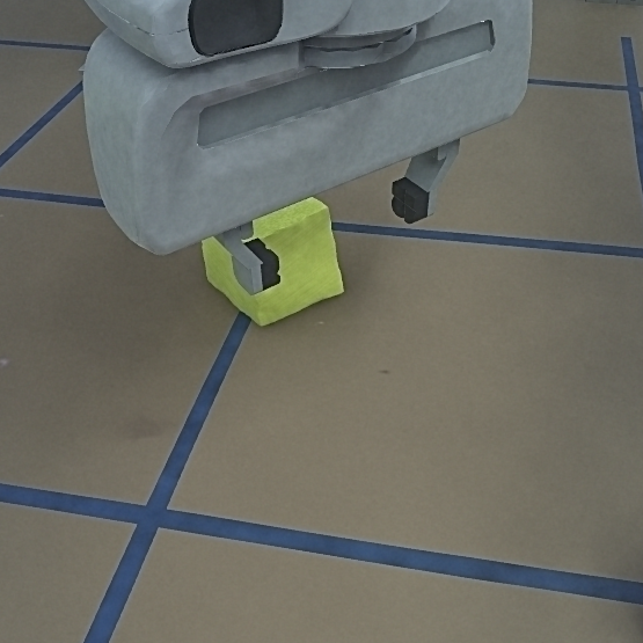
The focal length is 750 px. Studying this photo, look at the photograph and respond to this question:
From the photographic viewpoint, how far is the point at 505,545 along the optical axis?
323 millimetres

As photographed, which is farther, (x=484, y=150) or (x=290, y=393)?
(x=484, y=150)

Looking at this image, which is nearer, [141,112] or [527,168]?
[141,112]

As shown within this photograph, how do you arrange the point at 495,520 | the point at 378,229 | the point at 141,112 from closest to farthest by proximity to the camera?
the point at 141,112 < the point at 495,520 < the point at 378,229

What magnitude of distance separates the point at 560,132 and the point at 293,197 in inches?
14.40

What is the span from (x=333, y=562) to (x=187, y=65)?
208 mm

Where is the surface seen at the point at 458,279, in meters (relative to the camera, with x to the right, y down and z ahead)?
(0.085, -0.026, 0.459)

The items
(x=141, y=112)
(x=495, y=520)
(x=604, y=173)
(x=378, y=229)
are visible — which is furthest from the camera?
(x=604, y=173)

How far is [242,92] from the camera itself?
10.31 inches

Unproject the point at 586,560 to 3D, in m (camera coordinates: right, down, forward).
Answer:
(0.114, 0.102, 0.316)

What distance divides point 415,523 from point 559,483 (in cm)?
7.1

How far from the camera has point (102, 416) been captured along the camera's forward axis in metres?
0.39

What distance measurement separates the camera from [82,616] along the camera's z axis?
31.1 cm

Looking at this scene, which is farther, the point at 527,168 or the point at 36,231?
the point at 527,168

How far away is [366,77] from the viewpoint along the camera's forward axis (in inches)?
11.56

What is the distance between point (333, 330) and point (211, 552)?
0.15 metres

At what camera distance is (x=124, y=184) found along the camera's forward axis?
263 mm

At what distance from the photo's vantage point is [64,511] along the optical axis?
349mm

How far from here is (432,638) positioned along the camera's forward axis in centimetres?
29.5

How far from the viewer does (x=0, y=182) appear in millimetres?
563

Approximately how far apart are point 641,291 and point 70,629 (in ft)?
1.16

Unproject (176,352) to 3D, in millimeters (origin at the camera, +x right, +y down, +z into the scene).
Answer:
(-80, 17, 422)

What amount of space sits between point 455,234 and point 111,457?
258mm
